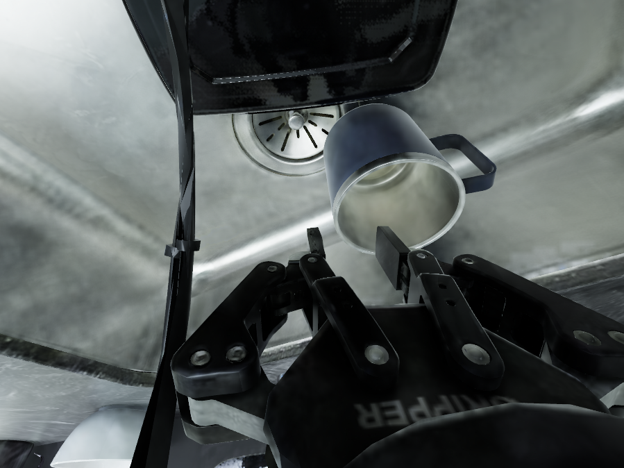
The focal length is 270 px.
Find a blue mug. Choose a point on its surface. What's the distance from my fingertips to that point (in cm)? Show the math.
Where the fingertips would meet: at (347, 241), depth ~ 17.2 cm
Blue mug: at (388, 179), depth ~ 27.0 cm
Forward = object depth - fingertip depth = 27.0 - 17.2 = 9.8 cm
Right of the fingertips ~ 5.9 cm
Down from the fingertips ~ -4.7 cm
Total distance = sqrt(forward**2 + right**2 + down**2) = sqrt(9.8**2 + 5.9**2 + (-4.7)**2) = 12.4 cm
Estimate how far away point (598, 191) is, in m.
0.206
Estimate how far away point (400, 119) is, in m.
0.208
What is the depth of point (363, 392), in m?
0.066
